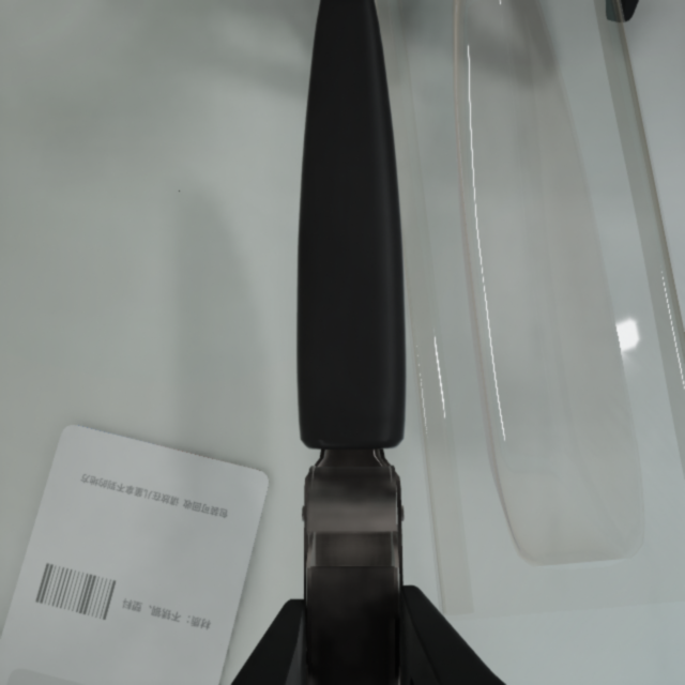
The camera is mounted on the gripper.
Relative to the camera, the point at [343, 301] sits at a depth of 12.2 cm.
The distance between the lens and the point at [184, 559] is 18.1 cm.
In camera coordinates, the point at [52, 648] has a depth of 17.8 cm.
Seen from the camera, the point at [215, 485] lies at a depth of 18.3 cm.
